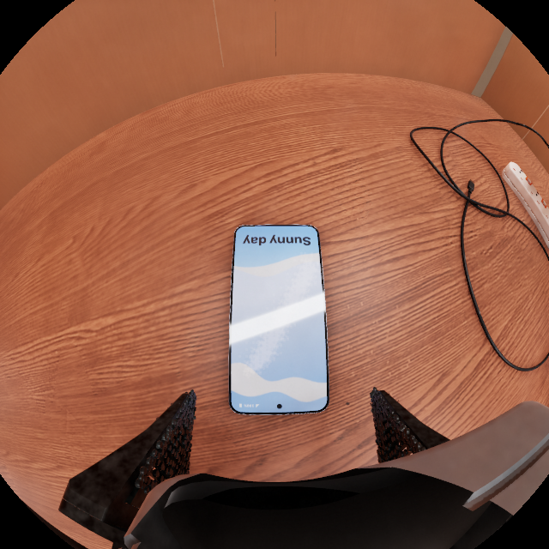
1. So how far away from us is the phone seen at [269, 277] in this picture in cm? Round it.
About 19 cm
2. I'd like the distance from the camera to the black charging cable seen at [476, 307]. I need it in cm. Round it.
About 18 cm
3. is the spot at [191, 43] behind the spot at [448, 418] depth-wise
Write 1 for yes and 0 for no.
1
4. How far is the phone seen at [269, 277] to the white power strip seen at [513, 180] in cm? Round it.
About 47 cm
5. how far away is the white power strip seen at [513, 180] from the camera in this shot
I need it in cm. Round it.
About 24 cm
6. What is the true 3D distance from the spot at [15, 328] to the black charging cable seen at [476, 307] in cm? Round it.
About 58 cm
